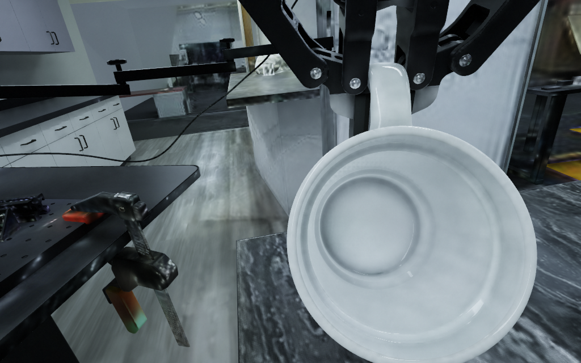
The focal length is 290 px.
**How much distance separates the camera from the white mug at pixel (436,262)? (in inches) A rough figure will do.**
about 6 inches

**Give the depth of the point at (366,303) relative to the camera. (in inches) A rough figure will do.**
about 6 inches

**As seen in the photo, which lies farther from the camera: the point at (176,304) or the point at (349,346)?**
the point at (176,304)

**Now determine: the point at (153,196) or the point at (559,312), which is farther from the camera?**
the point at (153,196)

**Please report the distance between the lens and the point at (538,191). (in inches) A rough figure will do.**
about 14 inches

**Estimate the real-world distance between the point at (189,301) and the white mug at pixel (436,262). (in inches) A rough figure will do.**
about 64 inches

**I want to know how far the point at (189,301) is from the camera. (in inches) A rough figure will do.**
about 61 inches

